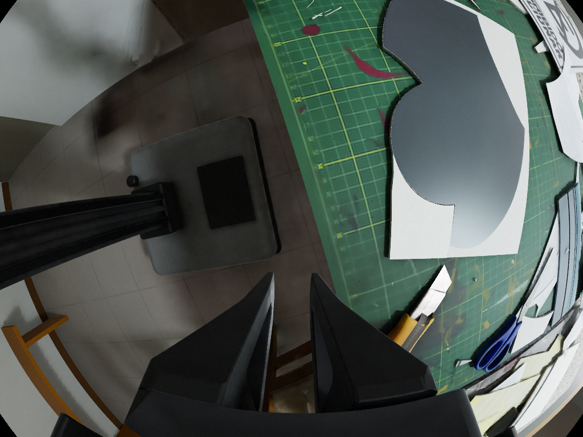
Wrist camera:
Input: Is the white board @ (480,161) at a shallower depth than the white offcut @ (526,334)? Answer yes or no.
Output: yes
Input: Guess how far the yellow utility knife @ (428,301) is from the lens. A rough figure will do.
Output: 0.17 metres
Input: Compute the norm of the vector from the yellow sticker sheets @ (492,404) to the white offcut @ (526,334). A rough figure will do.
Output: 0.12 metres
Input: The blue handled scissors @ (505,343) or the spot at (251,203): which one is farther away from the camera?
Output: the spot at (251,203)
Input: From where this photo was taken, how far away is the yellow sticker sheets @ (492,404)? A rough figure will do.
Output: 0.18 metres
Input: How far away does the spot at (550,265) sit from the point where this was shot? A rough figure will do.
Output: 0.16 metres
